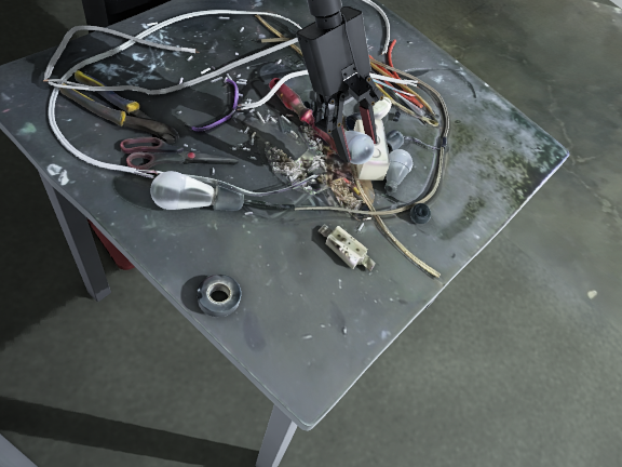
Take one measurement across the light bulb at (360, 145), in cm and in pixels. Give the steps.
Actual span ≈ 5.2 cm
Opposite edges: (357, 132), (364, 163)
Span in pixels = √((364 − 357)² + (163 − 132)²) = 32 px
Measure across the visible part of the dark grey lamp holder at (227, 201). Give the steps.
Actual span ≈ 8.3 cm
Opposite edges: (215, 197), (265, 202)
Span in pixels = √((265 − 215)² + (202 − 197)²) = 50 px
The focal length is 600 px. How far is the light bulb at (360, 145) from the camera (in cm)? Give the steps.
Depth = focal length × actual span / span in pixels = 600 × 5.2 / 32 = 97.5 cm
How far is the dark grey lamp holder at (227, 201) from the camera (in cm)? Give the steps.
Depth = focal length × actual span / span in pixels = 600 × 8.3 / 50 = 99.6 cm
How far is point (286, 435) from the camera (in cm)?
114.5
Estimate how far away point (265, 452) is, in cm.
135.5
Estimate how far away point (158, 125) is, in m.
1.04
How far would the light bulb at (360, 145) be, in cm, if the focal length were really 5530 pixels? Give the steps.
Depth = focal length × actual span / span in pixels = 5530 × 5.2 / 32 = 898.6 cm
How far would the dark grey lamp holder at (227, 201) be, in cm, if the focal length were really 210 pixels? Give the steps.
Depth = focal length × actual span / span in pixels = 210 × 8.3 / 50 = 34.9 cm
